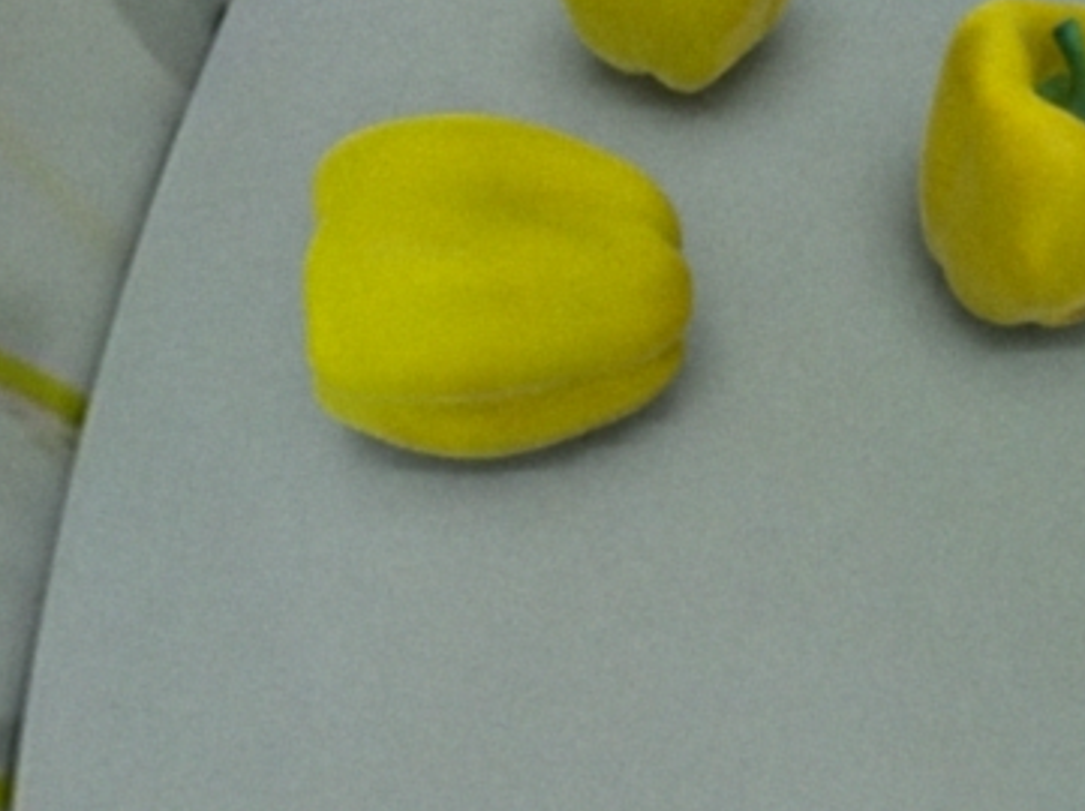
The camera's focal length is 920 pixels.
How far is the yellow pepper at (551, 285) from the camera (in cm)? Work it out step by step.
Actual span ≈ 8.4 cm
Endpoints: (304, 285), (694, 285)
Span in pixels = 694 - 304 = 390 px
Distance from the camera = focal length * actual span / span in pixels = 920 * 8.4 / 390 = 19.8 cm
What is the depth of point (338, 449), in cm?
23.6
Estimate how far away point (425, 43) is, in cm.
31.9
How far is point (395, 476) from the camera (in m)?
0.230
